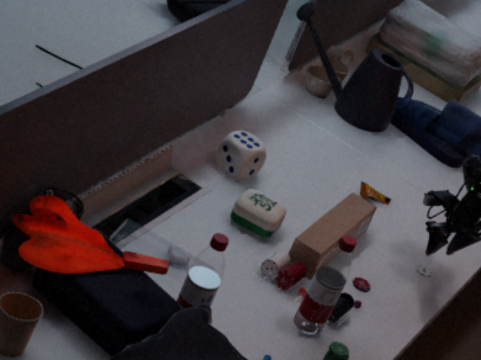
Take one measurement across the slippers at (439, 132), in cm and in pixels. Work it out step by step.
True size ≈ 15.0 cm
Endpoints: (427, 151), (459, 103)
Size in pixels = √((459 − 427)² + (151 − 103)²) = 58 px
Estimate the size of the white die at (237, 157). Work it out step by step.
True size ≈ 10.7 cm
Endpoints: (223, 172), (258, 138)
Size in pixels = √((258 − 223)² + (172 − 138)²) = 49 px
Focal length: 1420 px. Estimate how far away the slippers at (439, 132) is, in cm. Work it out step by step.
Distance from the camera = focal length × true size / size in pixels = 1420 × 15.0 / 58 = 367.2 cm
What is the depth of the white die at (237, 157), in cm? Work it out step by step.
Distance from the camera = focal length × true size / size in pixels = 1420 × 10.7 / 49 = 310.1 cm
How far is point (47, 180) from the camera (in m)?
2.69
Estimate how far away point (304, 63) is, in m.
3.65
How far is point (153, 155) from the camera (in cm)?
300.6
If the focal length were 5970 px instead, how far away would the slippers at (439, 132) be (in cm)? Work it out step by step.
Distance from the camera = focal length × true size / size in pixels = 5970 × 15.0 / 58 = 1544.0 cm
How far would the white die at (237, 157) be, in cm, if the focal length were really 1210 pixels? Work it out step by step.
Distance from the camera = focal length × true size / size in pixels = 1210 × 10.7 / 49 = 264.2 cm
